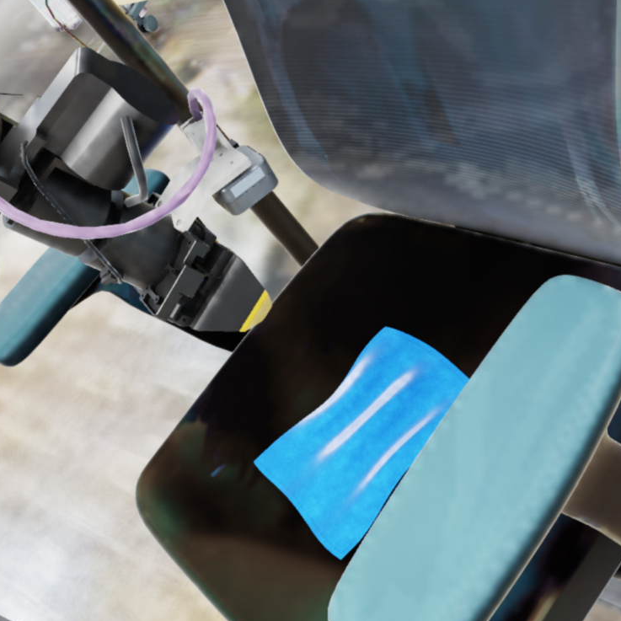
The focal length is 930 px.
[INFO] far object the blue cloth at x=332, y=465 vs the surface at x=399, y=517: The blue cloth at x=332, y=465
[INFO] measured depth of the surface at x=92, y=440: 81.2 inches
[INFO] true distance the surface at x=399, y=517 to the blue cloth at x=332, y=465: 14.0 inches
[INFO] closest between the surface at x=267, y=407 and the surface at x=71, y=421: The surface at x=267, y=407
